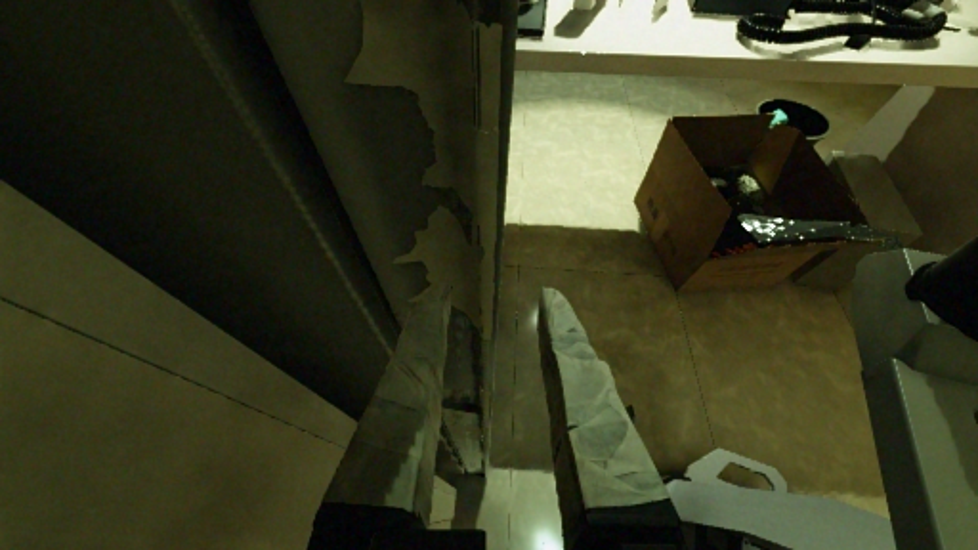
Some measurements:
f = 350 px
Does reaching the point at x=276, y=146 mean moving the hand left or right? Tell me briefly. The point at x=276, y=146 lies to the gripper's left.
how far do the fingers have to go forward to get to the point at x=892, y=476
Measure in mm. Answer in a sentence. Along the tool axis, the point at x=892, y=476 sits beyond the tool tip by 32 millimeters.
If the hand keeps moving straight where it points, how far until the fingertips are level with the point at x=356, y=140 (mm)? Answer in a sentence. For the fingertips to be even with the point at x=356, y=140, the arm must advance 15 millimeters.
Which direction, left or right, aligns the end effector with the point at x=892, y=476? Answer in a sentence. Relative to my fingers, the point at x=892, y=476 is on my right.
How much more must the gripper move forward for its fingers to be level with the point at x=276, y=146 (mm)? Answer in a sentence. Ignoring sideways offset, the point at x=276, y=146 is ahead of the fingertips along the tool axis by 15 millimeters.
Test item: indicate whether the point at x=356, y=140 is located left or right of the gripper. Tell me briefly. The point at x=356, y=140 is positioned to the gripper's left.
